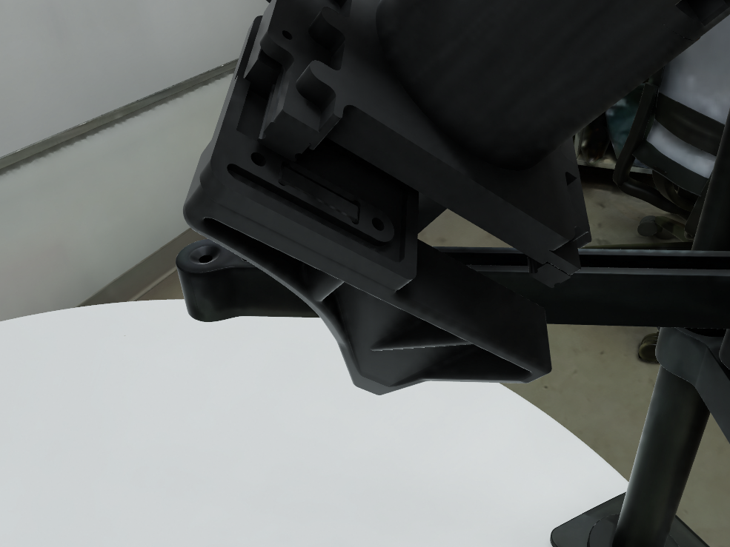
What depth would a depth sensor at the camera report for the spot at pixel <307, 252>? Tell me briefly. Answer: Around 134mm.
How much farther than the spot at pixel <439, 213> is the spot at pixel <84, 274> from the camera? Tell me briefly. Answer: 1515mm behind.
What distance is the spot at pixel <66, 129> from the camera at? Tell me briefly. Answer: 1609mm or so.
